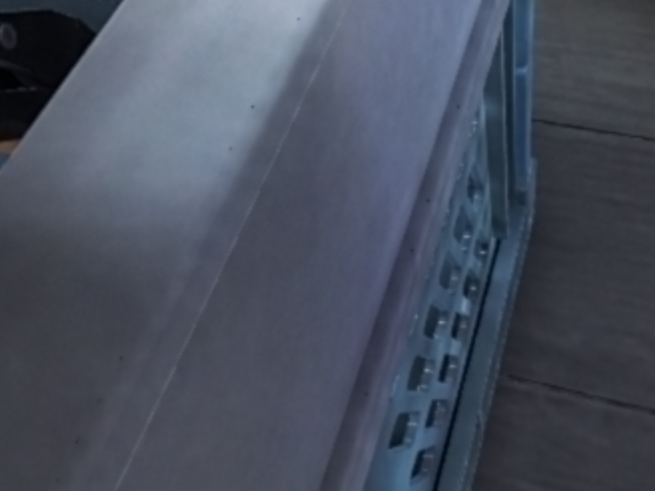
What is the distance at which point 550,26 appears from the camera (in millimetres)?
223

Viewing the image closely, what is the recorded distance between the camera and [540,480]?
0.159m

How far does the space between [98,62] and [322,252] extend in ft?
0.051

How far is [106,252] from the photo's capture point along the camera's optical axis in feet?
0.093

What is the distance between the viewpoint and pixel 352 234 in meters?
0.046

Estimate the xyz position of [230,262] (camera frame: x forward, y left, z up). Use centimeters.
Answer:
(3.2, 0.4, -0.1)

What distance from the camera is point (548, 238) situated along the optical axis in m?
0.186

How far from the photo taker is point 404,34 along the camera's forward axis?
4.7 cm

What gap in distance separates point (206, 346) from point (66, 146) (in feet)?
0.033

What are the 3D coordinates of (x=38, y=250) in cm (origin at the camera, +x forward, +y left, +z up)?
(2.9, 1.0, 0.0)

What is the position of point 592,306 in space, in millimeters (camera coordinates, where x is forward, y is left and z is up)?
(174, -69, -16)

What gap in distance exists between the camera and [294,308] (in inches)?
1.56

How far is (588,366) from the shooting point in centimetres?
16.8

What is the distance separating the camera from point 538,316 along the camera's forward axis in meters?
0.177
